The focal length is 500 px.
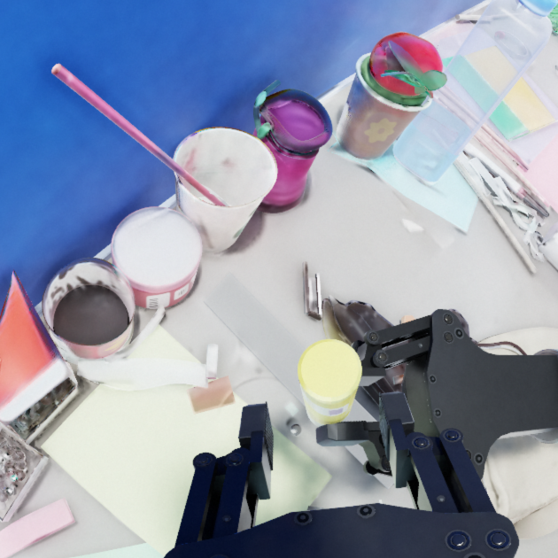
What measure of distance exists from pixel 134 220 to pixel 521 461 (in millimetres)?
383

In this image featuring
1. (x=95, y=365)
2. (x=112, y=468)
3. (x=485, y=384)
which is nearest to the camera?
(x=485, y=384)

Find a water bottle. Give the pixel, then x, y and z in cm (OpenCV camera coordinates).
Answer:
(484, 77), at (17.6, -17.8, 39.1)

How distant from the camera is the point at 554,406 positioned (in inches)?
9.55

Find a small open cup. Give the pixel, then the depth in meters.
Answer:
(104, 295), 0.360 meters

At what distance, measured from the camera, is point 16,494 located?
283mm

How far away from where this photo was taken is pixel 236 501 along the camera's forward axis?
0.132 meters

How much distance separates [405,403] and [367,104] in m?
0.343

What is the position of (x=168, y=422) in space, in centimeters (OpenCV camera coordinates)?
(-7.9, 10.1, 34.4)

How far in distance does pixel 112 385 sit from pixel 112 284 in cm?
7.4

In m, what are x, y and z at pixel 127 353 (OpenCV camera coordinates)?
(-0.111, 0.054, 0.355)

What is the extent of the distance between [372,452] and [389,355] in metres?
0.046

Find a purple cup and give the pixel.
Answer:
(302, 140)

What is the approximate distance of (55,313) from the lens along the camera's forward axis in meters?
0.344

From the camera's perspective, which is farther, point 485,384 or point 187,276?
point 187,276

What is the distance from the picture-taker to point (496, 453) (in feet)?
1.286

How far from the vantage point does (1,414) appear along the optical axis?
26.3 centimetres

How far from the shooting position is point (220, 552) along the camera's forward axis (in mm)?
113

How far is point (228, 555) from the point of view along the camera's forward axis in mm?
112
